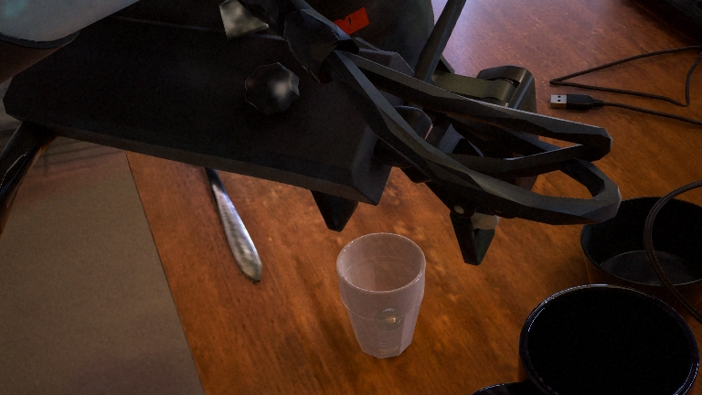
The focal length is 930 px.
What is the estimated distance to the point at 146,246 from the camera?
1889 millimetres

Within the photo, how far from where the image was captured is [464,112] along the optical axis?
200 millimetres

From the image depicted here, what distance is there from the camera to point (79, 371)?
1.63 m

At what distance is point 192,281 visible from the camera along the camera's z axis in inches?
24.35

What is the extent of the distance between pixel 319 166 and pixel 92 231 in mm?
1777

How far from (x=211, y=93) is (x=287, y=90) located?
0.095ft

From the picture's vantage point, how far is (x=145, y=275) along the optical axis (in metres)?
1.82

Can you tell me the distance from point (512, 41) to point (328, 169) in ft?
2.08

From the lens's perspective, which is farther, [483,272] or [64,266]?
[64,266]

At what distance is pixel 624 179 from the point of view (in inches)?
26.67

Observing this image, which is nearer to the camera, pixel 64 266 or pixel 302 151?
pixel 302 151

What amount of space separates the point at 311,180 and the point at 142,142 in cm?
5.7

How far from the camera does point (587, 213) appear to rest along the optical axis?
0.602 ft

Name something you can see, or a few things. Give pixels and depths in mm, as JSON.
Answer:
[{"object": "black cable", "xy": [681, 189], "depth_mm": 598}, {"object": "utensil", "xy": [250, 256], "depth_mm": 629}, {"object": "translucent small cup", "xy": [372, 262], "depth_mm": 558}]

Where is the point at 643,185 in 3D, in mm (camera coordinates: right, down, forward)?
(210, -9, 672)

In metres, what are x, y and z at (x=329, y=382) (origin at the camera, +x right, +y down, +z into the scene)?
(-0.013, 0.108, 0.546)

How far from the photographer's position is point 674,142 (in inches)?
27.93
